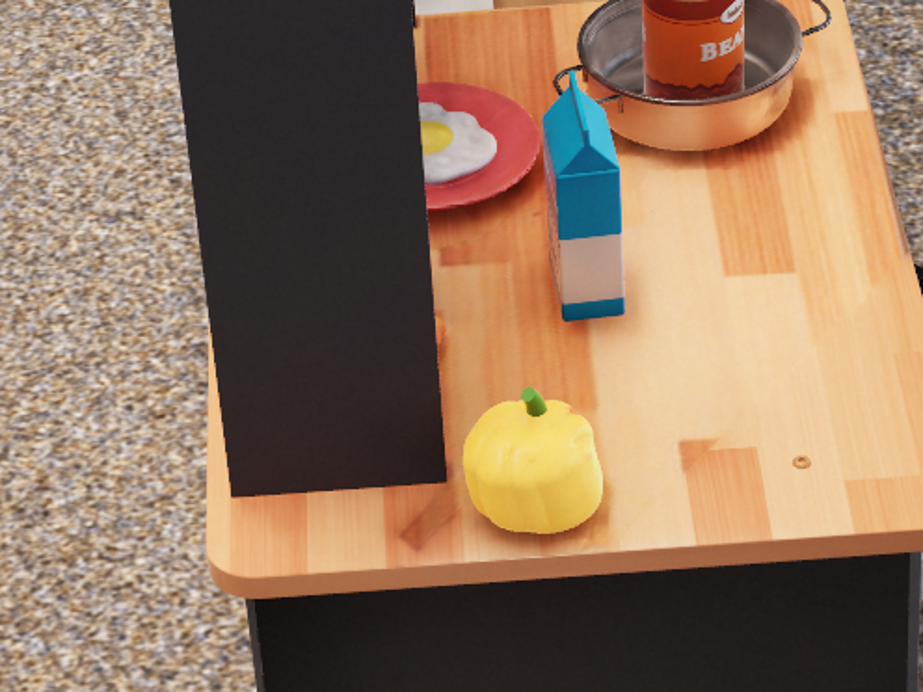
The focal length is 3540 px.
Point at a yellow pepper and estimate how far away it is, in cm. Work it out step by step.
Position in the image: (520, 480)
Edges: (515, 401), (548, 533)
Apparent span = sqrt((548 - 515)^2 + (533 - 401)^2) = 136 px
Real span ≈ 5.1 cm
Distance from the camera = focal length * real span / apparent span = 3540 * 5.1 / 136 = 132.8 cm
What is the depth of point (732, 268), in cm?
146.7
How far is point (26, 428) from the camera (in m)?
2.265
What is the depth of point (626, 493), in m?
1.359
